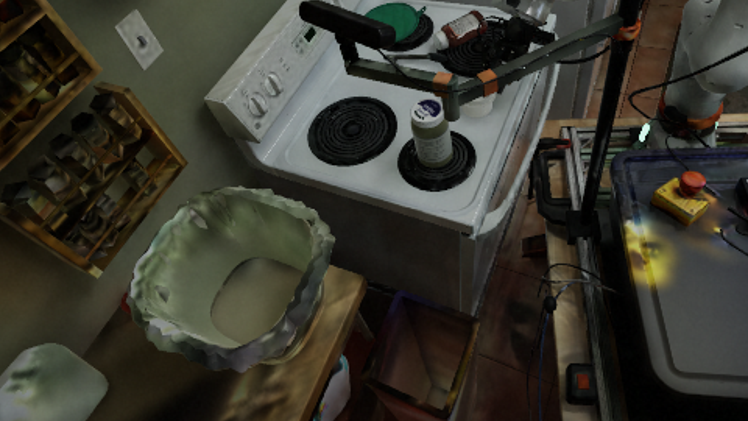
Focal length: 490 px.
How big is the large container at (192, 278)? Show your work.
Actual size ≈ 33.5 cm
Opposite edges: (199, 363), (267, 188)
Size in the image = √((267 − 199)² + (363 − 188)²) = 188 px
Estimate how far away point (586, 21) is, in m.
1.680
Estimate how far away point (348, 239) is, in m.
1.475
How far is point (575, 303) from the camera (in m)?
1.103
